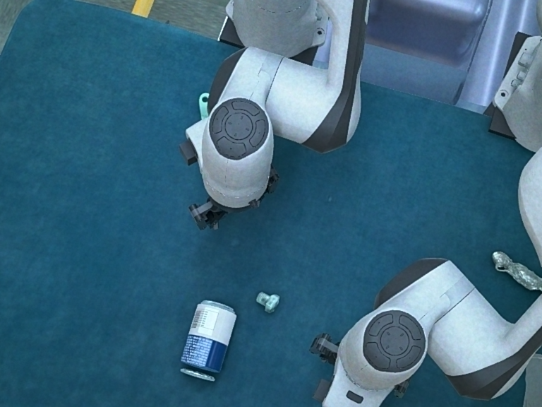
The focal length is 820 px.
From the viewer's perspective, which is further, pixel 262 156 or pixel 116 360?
pixel 116 360

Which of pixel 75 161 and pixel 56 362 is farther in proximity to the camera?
pixel 75 161

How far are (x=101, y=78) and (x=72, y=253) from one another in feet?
1.031

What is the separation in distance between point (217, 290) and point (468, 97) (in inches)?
32.73

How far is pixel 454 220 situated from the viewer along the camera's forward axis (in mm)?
1378

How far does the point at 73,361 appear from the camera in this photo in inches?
50.51

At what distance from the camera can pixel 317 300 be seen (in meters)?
1.328

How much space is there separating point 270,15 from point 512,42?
77.6cm

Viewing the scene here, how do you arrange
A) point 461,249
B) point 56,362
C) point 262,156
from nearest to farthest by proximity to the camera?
point 262,156 → point 56,362 → point 461,249

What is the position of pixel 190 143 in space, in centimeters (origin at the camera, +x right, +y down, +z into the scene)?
(-10.8, -8.0, 109.7)

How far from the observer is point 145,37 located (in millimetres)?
1452

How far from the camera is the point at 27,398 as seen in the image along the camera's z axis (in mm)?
1263

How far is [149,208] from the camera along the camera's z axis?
4.465 feet

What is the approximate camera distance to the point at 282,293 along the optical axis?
52.32 inches

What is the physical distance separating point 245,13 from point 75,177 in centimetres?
39.8

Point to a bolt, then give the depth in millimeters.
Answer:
(265, 299), 1305 millimeters

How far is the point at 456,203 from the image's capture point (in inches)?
54.61

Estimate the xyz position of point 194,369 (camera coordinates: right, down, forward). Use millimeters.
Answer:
(-121, 262, 1287)
